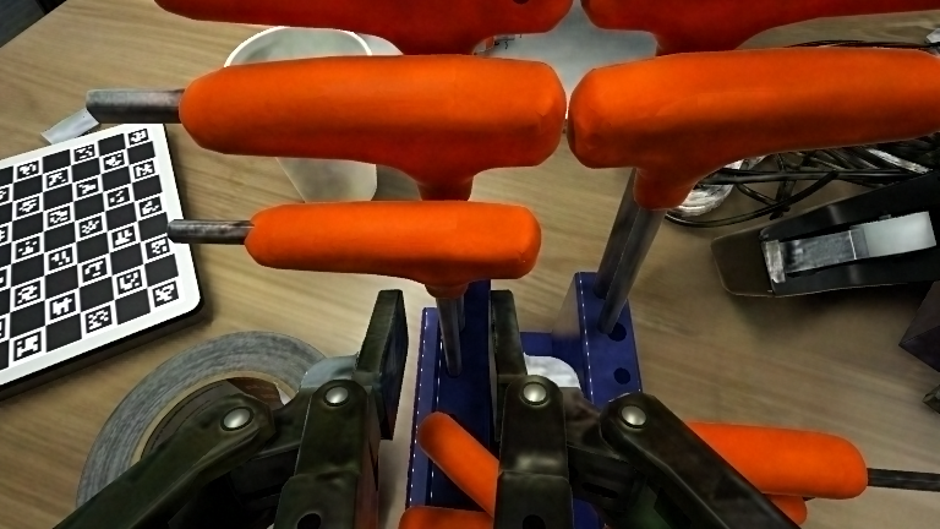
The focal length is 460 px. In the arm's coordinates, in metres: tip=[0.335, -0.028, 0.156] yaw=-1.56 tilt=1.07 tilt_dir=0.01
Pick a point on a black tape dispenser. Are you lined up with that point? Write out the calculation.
Black tape dispenser: at (765, 257)
Going straight down, the gripper lands at: (453, 385)
Error right in the picture ≈ 0.173 m
Error up in the picture ≈ 0.078 m
Picture right, in the arm's axes = (cos(yaw), sin(yaw)) = (cos(-1.56), sin(-1.56)) = (0.011, -1.000)
Picture up, in the arm's axes = (-sin(yaw), cos(yaw)) = (1.000, 0.011)
Move = error right × picture right + error up × picture up = 0.173 × (0.011, -1.000) + 0.078 × (1.000, 0.011) = (0.080, -0.172) m
Goal = tip + move = (0.335, -0.028) + (0.080, -0.172) = (0.415, -0.200) m
Length of the move = √(0.080² + (-0.172)²) = 0.190 m
Lined up (within 0.02 m)? 0.190 ≥ 0.02, so no
